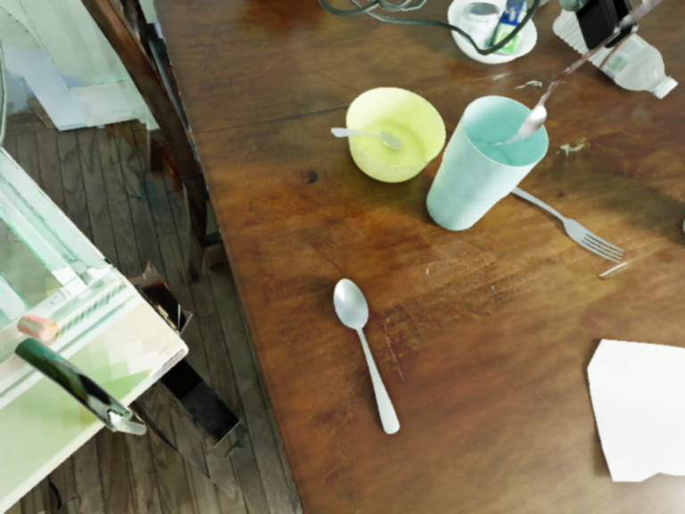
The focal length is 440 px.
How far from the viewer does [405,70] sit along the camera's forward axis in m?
0.63

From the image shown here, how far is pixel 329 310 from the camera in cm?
46.4

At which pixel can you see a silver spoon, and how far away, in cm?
[345,298], 46.7 cm

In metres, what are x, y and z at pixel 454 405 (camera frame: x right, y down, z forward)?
(0.113, 0.149, 0.440)

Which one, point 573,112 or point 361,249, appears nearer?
point 361,249

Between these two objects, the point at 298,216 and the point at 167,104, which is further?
the point at 167,104

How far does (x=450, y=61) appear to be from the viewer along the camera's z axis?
65.4 cm

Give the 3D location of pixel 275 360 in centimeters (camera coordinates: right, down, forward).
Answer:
(-6.7, 10.2, 43.4)

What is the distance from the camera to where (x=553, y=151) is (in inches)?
23.86

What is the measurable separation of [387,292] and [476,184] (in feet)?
0.48

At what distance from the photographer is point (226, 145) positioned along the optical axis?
1.750 feet

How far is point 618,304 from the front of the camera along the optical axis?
1.696 ft

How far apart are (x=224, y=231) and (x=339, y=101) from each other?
0.24m

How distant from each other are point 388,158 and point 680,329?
1.316ft

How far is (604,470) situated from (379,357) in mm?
247

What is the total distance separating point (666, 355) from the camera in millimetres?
495

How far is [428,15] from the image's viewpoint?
2.267 feet
